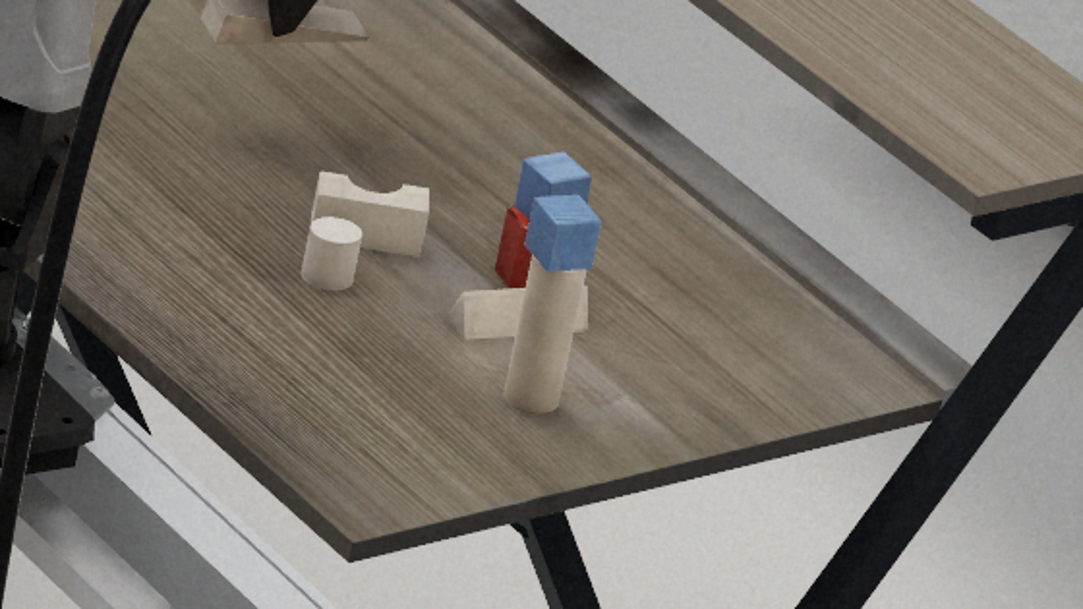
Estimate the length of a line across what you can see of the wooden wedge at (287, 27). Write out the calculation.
Physical size ≈ 9.2 cm
Edges: (201, 13), (362, 40)
Size in pixels = √((362 - 201)² + (40 - 13)²) = 163 px
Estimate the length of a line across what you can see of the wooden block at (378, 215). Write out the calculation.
Physical size ≈ 6.3 cm
Edges: (313, 205), (426, 223)
Size in pixels = √((426 - 313)² + (223 - 205)²) = 114 px
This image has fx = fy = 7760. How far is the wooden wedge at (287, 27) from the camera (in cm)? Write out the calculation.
Distance from the camera = focal length · physical size / size in pixels = 7760 · 9.2 / 163 = 438.0 cm
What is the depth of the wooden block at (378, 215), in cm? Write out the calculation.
Distance from the camera = focal length · physical size / size in pixels = 7760 · 6.3 / 114 = 428.8 cm
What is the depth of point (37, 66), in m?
3.98
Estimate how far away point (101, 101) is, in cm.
369.9
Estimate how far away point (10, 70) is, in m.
3.98
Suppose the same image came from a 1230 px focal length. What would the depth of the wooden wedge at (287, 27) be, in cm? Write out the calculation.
Distance from the camera = focal length · physical size / size in pixels = 1230 · 9.2 / 163 = 69.4 cm
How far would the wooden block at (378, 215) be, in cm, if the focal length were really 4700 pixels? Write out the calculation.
Distance from the camera = focal length · physical size / size in pixels = 4700 · 6.3 / 114 = 259.7 cm
